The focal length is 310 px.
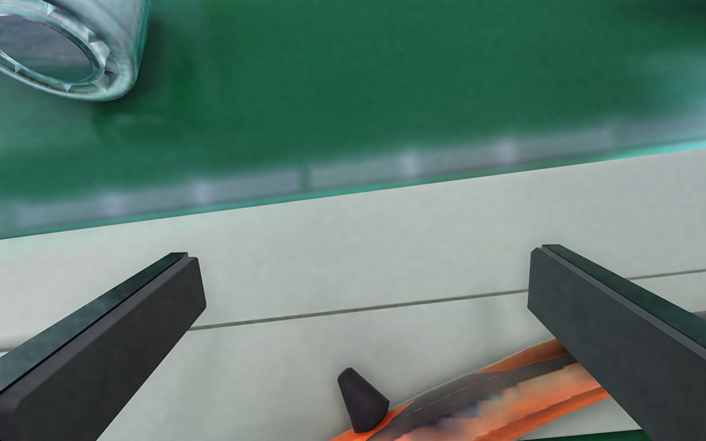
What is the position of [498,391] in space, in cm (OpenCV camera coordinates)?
(3.5, 4.1, 7.4)

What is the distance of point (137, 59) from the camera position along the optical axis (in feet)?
0.433

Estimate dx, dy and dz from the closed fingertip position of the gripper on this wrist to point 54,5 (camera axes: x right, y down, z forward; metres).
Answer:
(-0.103, -0.087, 0.028)

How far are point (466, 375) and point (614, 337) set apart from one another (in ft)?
0.137

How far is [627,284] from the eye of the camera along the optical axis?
2.17 inches

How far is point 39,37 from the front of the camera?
11.3cm

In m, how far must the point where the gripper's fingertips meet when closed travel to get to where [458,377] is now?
0.040

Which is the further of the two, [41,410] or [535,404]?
[535,404]

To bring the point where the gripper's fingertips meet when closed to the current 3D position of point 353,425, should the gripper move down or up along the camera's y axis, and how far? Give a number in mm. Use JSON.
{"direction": "down", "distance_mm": 38}

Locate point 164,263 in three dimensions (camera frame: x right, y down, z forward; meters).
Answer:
(-0.042, 0.010, 0.069)

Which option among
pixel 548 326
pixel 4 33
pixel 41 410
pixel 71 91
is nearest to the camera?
pixel 41 410

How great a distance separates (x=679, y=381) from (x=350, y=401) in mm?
63

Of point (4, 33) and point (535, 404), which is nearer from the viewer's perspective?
point (535, 404)

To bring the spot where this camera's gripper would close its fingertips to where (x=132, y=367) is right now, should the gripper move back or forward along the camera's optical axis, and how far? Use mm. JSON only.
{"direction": "back", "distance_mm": 24}

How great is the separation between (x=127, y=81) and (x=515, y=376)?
180 millimetres

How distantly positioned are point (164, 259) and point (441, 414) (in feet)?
0.245

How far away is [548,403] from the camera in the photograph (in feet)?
0.237

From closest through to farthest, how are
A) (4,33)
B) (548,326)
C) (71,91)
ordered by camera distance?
(548,326) < (4,33) < (71,91)

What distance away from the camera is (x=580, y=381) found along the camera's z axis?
0.237 feet

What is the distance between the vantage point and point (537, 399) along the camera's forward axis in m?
0.072

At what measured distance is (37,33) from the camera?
4.38 inches

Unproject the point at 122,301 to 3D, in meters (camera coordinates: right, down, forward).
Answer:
(-0.041, 0.014, 0.054)

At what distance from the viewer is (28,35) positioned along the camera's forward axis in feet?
0.366

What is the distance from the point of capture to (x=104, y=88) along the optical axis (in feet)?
0.459

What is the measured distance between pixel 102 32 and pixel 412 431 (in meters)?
0.164

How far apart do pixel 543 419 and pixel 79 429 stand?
0.295ft

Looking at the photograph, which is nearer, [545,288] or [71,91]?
[545,288]
